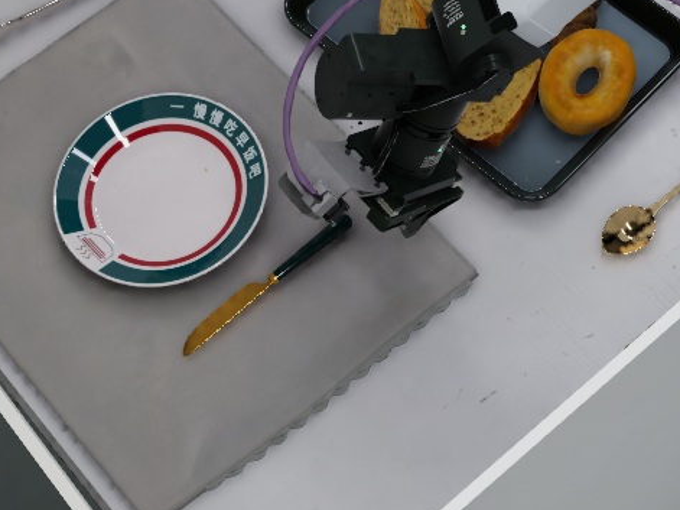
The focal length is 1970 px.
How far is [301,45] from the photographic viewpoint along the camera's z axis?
74.80 inches

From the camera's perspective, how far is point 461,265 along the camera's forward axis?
1771mm

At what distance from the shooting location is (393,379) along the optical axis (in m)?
1.740

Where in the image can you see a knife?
(322, 241)

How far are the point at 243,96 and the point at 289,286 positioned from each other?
207 millimetres

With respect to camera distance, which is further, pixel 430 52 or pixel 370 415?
pixel 370 415

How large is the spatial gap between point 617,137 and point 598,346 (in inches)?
8.24

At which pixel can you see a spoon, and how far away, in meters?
(633, 226), 1.772 meters

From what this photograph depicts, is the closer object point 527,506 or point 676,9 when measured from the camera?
point 527,506

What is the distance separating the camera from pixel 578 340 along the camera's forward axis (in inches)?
68.31

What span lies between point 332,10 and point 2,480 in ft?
3.108

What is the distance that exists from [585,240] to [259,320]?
30.4 cm

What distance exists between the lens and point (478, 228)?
70.60 inches

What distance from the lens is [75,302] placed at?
1.803m

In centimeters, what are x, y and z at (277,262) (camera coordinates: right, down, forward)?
(-5.7, 0.7, 179.7)

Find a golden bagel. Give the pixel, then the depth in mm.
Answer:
[591,52], 1810 mm

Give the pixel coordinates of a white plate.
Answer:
[191,178]

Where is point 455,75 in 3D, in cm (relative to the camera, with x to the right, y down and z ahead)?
(9.0, -13.9, 152.6)

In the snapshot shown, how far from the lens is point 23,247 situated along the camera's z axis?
1834 mm

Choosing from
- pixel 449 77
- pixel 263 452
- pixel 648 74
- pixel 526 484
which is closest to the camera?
pixel 526 484

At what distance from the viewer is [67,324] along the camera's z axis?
70.66 inches
